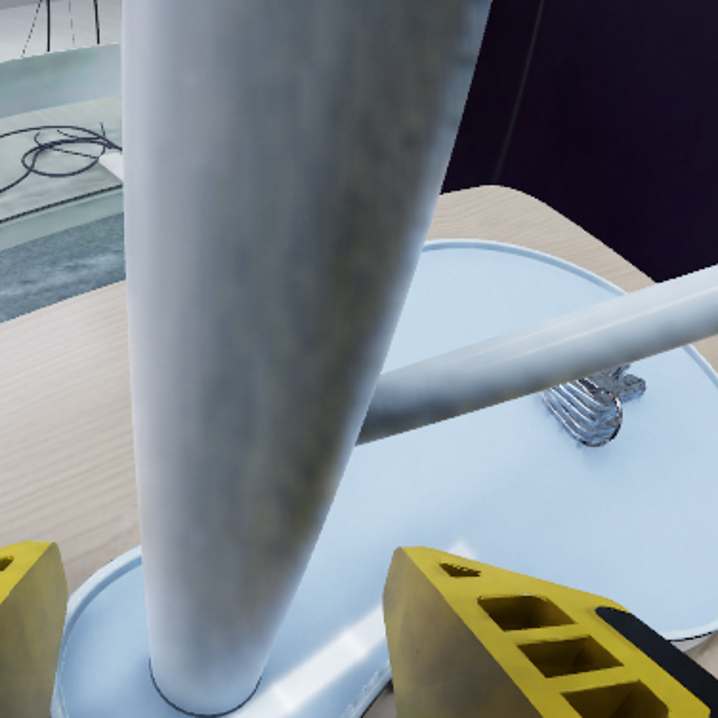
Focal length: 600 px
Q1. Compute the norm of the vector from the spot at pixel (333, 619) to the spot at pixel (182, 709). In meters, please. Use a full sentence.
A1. The spot at pixel (333, 619) and the spot at pixel (182, 709) are 0.035 m apart.

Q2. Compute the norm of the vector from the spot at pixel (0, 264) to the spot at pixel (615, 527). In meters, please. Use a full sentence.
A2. The spot at pixel (0, 264) and the spot at pixel (615, 527) are 1.317 m apart.

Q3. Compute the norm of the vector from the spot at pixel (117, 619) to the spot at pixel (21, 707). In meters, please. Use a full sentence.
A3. The spot at pixel (117, 619) and the spot at pixel (21, 707) are 0.038 m apart.

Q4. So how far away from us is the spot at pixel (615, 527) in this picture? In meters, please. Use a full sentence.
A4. The spot at pixel (615, 527) sits 0.152 m from the camera.

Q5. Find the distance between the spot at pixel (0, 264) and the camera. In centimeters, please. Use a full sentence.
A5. Looking through the camera, the spot at pixel (0, 264) is about 113.5 cm away.

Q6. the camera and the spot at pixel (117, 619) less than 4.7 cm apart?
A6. No

